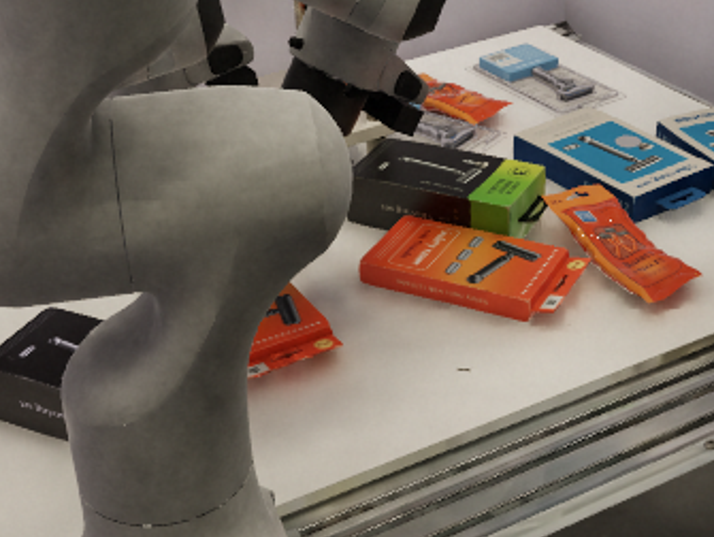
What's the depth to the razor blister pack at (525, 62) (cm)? Approximately 169 cm
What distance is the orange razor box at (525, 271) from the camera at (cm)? Approximately 125 cm
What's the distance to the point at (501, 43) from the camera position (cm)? Approximately 181 cm
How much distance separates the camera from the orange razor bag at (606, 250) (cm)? Approximately 129 cm
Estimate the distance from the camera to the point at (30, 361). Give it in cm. Approximately 112 cm
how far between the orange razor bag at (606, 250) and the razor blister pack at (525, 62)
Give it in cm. Approximately 47 cm
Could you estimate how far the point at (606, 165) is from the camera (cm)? Approximately 141 cm
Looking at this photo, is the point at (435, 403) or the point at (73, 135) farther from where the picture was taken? The point at (435, 403)
